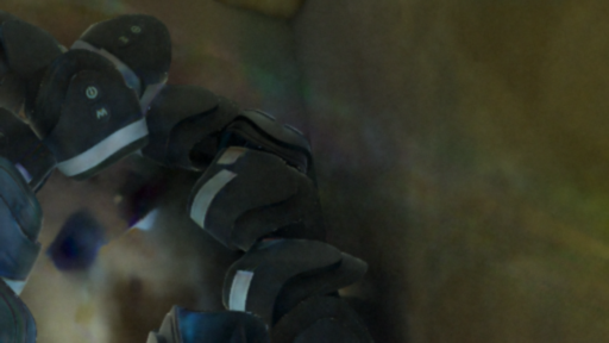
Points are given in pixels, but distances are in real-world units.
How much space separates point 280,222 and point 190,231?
0.053 metres

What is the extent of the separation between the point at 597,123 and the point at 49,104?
0.240 metres

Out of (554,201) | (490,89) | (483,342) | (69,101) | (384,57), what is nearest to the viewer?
(554,201)

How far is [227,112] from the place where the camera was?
0.383m

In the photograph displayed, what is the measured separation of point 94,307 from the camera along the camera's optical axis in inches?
12.07

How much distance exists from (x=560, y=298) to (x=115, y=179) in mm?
242

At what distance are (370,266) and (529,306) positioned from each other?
12.1cm

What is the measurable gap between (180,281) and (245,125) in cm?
9.6

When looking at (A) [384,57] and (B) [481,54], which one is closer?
(B) [481,54]

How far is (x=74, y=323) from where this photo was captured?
29.7 centimetres

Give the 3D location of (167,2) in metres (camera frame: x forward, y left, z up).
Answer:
(0.549, 0.108, 0.133)

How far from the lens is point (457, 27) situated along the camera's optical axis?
0.319 m

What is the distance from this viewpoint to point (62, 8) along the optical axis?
47.5 centimetres

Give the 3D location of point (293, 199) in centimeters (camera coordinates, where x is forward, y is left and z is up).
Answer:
(34.5, 0.6, -1.4)

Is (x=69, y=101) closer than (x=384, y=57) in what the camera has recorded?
Yes

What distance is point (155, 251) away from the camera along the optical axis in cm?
34.3

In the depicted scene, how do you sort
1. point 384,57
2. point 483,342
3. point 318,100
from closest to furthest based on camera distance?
point 483,342, point 384,57, point 318,100

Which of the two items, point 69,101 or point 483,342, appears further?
point 69,101

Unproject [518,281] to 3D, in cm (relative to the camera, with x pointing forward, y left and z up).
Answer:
(23.9, -7.3, -3.8)

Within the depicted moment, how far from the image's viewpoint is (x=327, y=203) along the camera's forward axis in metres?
0.406

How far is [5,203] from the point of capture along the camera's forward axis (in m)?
0.262

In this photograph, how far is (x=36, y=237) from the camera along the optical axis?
0.912ft

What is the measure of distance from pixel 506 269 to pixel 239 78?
0.952 ft
